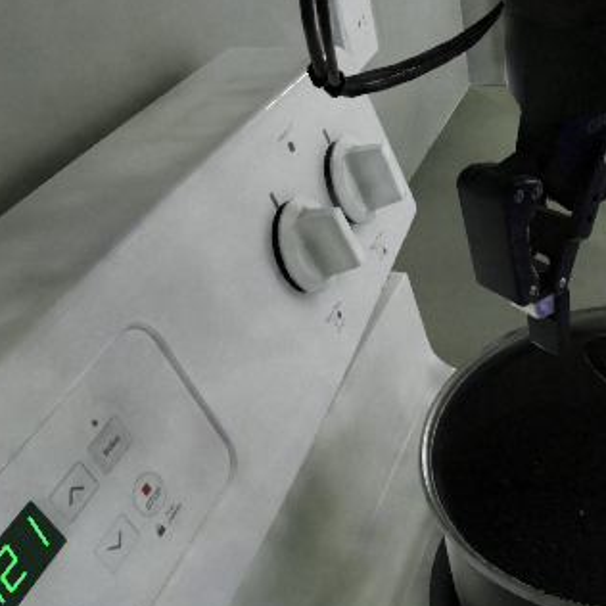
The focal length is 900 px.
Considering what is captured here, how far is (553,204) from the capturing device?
886 mm

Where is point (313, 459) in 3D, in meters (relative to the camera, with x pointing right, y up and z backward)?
(0.008, -0.093, -0.538)

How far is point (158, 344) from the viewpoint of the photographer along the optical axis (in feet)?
1.340

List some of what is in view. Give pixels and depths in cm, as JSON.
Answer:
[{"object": "stove knob", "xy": [323, 234], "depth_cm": 48.5}]

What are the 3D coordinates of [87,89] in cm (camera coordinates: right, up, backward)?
(-11.4, 11.6, -53.3)

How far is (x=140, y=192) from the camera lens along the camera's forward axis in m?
0.434

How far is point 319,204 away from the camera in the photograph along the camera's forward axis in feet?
1.727

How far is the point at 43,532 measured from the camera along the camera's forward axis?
0.347m

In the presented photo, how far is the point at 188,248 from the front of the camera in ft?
1.414

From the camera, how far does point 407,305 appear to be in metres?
0.663

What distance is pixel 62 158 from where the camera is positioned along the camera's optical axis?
519 mm
